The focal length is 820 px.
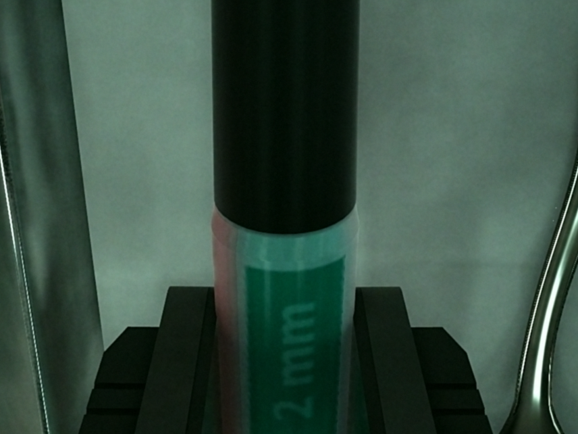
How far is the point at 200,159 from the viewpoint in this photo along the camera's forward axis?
129 millimetres

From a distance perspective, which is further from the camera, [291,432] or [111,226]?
[111,226]

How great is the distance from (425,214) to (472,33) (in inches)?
1.25

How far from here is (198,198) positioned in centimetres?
13.3

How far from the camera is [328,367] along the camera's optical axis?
0.096 meters

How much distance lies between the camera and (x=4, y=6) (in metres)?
0.112

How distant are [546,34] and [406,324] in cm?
5.4

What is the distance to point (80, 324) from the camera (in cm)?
14.8

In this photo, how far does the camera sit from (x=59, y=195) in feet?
0.437

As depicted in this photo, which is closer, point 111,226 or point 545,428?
point 111,226

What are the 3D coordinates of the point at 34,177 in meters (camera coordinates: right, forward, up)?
(-0.040, 0.127, 0.006)

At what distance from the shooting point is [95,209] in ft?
0.424

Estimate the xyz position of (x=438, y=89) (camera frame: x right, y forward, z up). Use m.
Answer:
(0.023, 0.127, 0.020)

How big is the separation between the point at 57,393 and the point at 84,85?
6.1 centimetres

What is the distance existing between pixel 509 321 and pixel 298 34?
0.302ft

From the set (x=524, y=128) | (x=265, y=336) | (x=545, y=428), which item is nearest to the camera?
(x=265, y=336)

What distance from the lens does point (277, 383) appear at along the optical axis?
95mm

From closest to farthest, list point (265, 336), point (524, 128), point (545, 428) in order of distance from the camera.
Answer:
point (265, 336)
point (524, 128)
point (545, 428)

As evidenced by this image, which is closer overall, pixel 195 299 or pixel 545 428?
pixel 195 299

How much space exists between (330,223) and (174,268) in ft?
0.191

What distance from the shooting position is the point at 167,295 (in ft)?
0.333

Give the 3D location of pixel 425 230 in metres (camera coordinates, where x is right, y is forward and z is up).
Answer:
(0.023, 0.141, -0.002)
